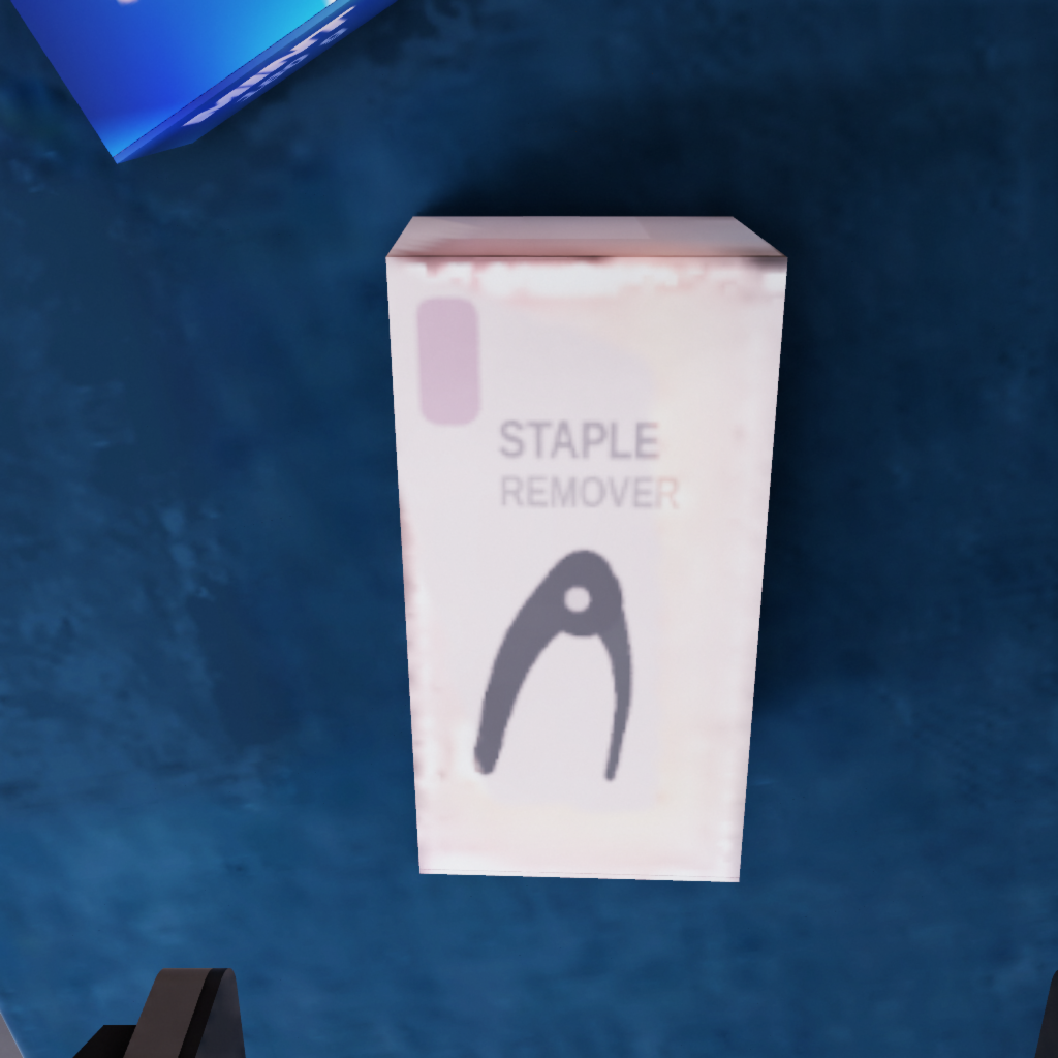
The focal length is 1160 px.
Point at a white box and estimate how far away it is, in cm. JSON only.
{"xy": [612, 602], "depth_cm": 21.7}
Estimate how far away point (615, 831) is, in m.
0.237
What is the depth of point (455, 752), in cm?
23.0
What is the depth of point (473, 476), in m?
0.208
